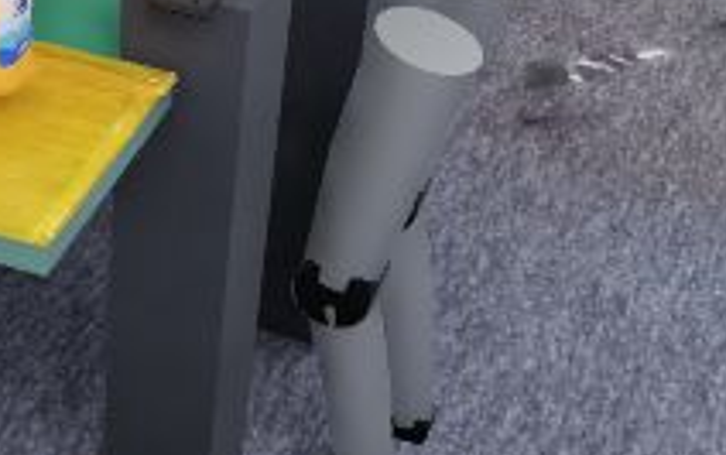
Seen from the camera, the spot at pixel <371, 446> lies at a depth of 2.09 m.
Seen from the camera, the spot at pixel <398, 278> lies at a depth of 2.18 m.
Seen from the camera, the spot at pixel <145, 374> lies at a depth of 1.93 m.
Seen from the camera, the spot at pixel <121, 196> lies at a depth of 1.79 m.
Seen from the camera, the spot at pixel <159, 118> lies at a depth of 1.67 m.
Seen from the camera, the spot at pixel <440, 121> lies at a depth of 1.79 m.
The distance of the spot at pixel <371, 446> from the spot at pixel <419, 391> is about 0.23 m.
As the crow flies, the spot at pixel <145, 374> to the spot at pixel <398, 278> is 0.41 m.
